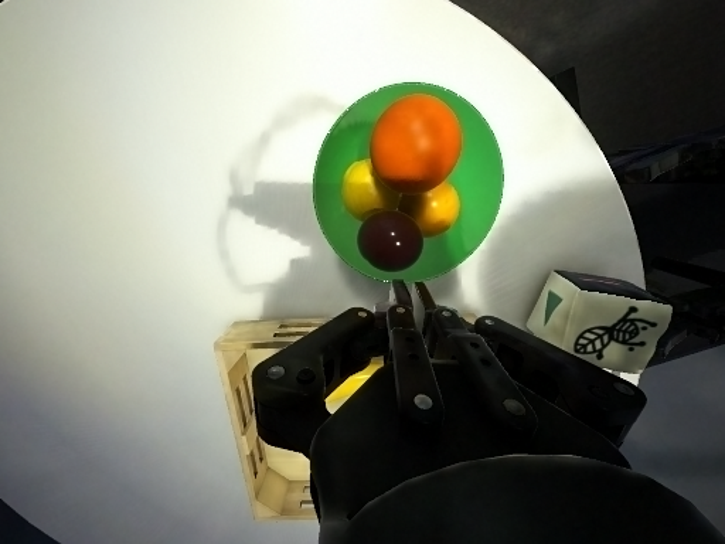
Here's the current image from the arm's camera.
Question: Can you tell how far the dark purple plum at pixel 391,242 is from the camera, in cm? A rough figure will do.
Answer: Approximately 22 cm

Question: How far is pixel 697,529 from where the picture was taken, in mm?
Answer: Approximately 36 mm

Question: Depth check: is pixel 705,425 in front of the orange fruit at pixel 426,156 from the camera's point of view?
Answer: No

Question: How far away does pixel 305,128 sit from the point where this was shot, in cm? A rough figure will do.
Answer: Approximately 28 cm

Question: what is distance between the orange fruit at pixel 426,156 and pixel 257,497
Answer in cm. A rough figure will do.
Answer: Approximately 47 cm

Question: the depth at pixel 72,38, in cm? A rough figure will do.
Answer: Approximately 26 cm

